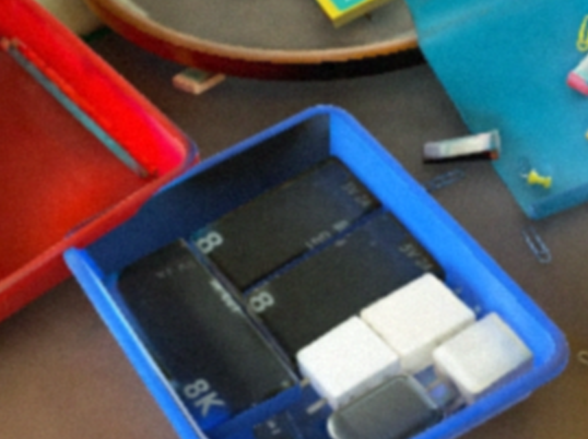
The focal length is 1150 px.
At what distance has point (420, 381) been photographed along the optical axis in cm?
67.0

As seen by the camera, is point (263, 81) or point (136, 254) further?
point (263, 81)

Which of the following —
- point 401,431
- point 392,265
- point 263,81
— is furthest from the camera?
point 263,81

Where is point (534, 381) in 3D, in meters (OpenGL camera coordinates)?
(0.129, -0.087, -0.608)

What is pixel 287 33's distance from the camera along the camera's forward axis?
872mm

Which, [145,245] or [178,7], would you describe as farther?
[178,7]

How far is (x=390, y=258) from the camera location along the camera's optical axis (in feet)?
2.34

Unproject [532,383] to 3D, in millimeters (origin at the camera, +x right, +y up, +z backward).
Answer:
(128, -88, -607)

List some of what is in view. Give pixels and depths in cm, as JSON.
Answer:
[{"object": "power bank", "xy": [215, 350], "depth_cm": 68.0}, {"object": "blue bin", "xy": [162, 217], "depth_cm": 74.6}]

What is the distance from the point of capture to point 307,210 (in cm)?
75.0

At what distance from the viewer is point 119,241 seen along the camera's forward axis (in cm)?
73.8

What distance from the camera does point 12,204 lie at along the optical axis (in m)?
0.80

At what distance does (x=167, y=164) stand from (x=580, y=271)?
0.28 meters

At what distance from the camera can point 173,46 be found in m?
0.86

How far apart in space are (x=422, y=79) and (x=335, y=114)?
114 mm

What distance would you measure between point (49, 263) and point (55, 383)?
0.07m

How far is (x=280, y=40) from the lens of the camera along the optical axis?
86.8cm

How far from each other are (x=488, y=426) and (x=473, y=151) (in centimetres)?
21.0
